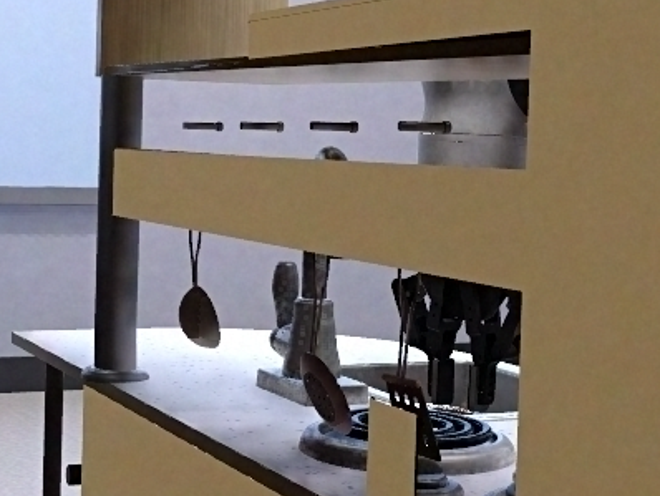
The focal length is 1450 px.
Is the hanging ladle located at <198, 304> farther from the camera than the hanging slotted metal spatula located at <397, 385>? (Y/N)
Y
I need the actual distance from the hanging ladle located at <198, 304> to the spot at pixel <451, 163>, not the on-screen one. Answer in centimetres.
25.1 cm
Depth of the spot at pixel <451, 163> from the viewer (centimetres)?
114.6 cm
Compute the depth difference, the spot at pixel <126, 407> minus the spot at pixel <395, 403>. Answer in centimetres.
34.1 cm
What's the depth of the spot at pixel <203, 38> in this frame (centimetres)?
121.0 cm
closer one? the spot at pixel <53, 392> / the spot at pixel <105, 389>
The spot at pixel <105, 389>
